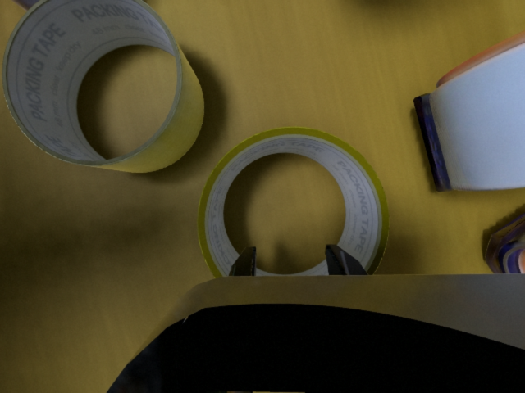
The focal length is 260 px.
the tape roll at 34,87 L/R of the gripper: left
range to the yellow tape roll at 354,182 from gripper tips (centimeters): 4.7
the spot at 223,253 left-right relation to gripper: left
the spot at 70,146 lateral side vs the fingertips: left
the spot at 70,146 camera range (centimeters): 14.0
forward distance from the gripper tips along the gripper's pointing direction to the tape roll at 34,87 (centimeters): 5.1
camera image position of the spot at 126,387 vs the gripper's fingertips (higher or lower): lower
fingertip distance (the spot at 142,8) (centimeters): 12.9
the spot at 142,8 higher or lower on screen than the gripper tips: higher
